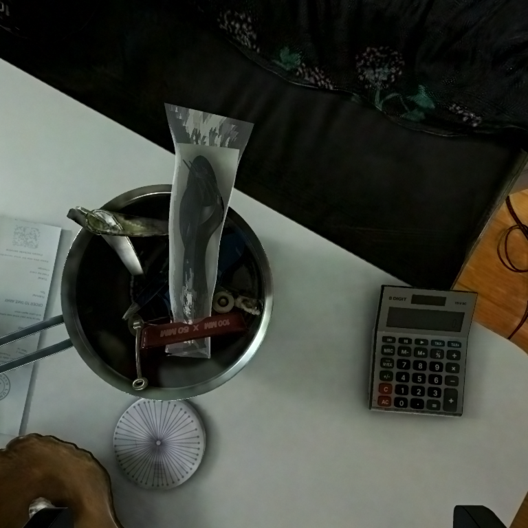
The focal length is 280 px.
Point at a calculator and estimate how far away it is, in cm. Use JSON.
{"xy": [425, 348], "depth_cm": 30.8}
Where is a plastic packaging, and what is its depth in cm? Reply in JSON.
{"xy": [194, 211], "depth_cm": 21.2}
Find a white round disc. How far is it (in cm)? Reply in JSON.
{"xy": [161, 447], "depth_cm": 31.6}
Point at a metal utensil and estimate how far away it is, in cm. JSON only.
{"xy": [99, 224], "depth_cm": 21.8}
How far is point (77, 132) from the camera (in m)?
0.34
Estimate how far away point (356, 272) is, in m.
0.33
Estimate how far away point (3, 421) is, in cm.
32.5
